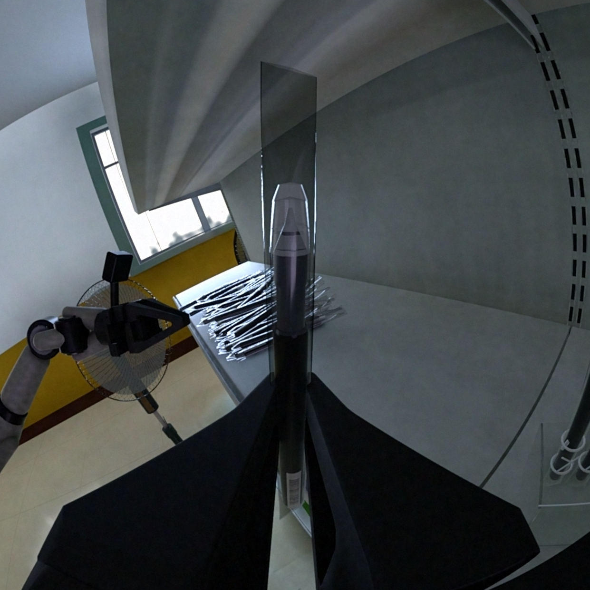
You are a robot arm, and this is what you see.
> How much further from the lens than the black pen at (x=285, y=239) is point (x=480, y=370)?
Point (x=480, y=370) is farther from the camera than the black pen at (x=285, y=239) by 16 cm.
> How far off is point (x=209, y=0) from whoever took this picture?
Point (x=209, y=0) appears at a camera distance of 8 cm.
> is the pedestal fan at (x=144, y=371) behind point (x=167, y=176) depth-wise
yes
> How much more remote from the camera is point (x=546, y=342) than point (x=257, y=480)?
Depth-wise, point (x=546, y=342) exceeds point (x=257, y=480) by 16 cm.
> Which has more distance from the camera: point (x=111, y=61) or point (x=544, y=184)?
Between point (x=111, y=61) and point (x=544, y=184), the one that lies farther from the camera is point (x=544, y=184).
